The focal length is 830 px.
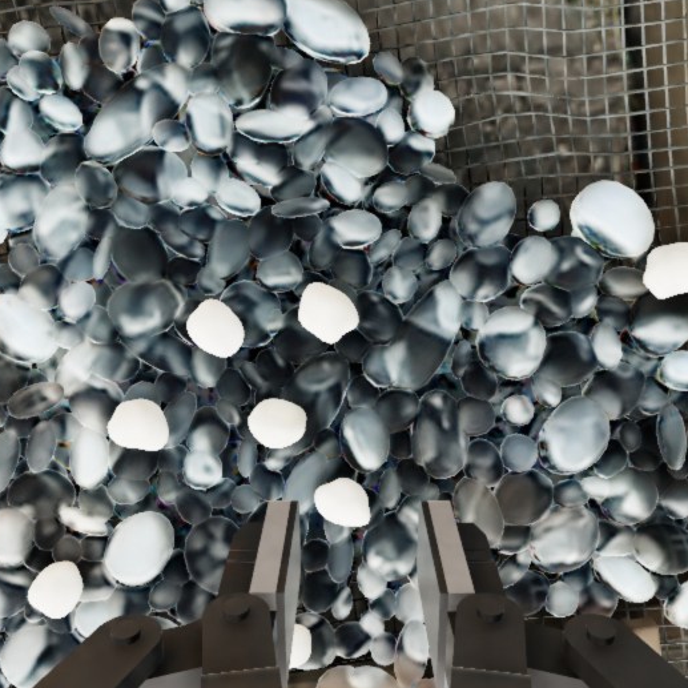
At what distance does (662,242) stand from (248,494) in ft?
0.739

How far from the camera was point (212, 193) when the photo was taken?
13.31 inches

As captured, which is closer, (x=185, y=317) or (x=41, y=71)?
(x=41, y=71)

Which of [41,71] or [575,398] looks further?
[575,398]

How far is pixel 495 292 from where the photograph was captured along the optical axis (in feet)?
1.131

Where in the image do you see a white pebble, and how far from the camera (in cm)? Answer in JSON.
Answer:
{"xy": [277, 427], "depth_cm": 33.5}

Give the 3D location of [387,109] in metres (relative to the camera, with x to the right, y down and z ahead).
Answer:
(0.018, -0.095, 0.335)

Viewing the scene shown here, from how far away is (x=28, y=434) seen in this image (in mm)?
358

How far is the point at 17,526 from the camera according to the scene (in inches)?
14.05

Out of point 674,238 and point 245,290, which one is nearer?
point 245,290

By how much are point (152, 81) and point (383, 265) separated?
0.393ft

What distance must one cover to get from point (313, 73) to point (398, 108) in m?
0.038

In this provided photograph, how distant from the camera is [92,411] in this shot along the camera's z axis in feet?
1.154

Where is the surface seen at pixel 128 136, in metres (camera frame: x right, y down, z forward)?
(-0.085, -0.082, 0.327)

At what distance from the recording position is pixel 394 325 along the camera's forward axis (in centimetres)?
35.0

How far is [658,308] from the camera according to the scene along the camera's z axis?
1.108ft

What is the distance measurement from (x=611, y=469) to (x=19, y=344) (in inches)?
10.07

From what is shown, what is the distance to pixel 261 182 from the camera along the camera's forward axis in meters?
0.337
